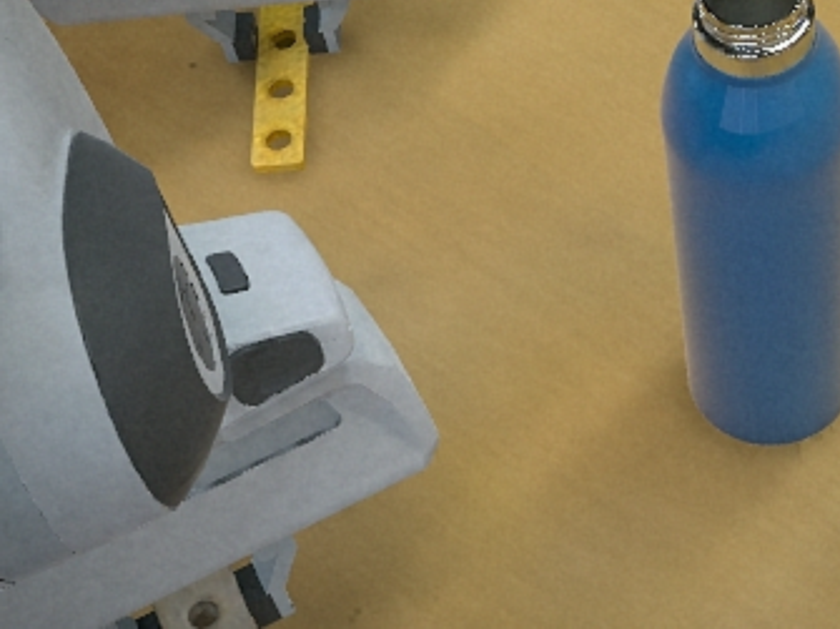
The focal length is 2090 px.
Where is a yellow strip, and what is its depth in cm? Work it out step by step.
Position in the image: (287, 21)
Opposite edges: (255, 84), (308, 87)
Size in pixels = sqrt((308 - 255)^2 + (87 - 84)^2) = 53 px
Actual size ≈ 2.5 cm
Distance from the camera = focal length * actual size / size in pixels = 2090 * 2.5 / 53 = 98.6 cm
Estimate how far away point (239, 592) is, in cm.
74.5
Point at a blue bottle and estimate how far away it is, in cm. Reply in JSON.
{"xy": [791, 204], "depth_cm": 70.8}
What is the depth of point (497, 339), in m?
0.88
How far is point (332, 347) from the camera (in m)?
0.66
